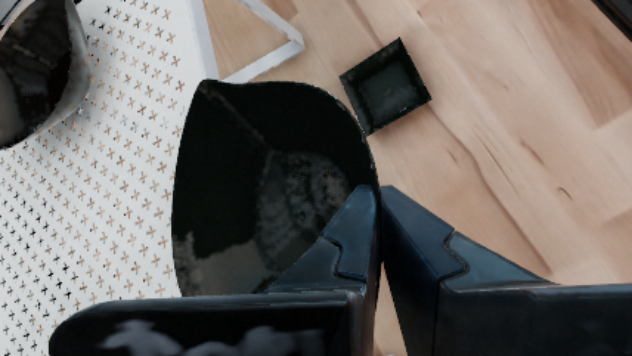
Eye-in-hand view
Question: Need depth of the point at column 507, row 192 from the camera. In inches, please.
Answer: 10.3 inches.

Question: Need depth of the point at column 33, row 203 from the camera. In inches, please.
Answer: 10.9 inches.

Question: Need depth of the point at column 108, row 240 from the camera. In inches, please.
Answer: 9.2 inches.

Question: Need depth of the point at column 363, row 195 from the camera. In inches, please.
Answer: 3.8 inches.

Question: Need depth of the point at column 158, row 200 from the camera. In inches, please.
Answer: 8.5 inches.

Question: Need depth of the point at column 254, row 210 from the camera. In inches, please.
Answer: 6.0 inches.

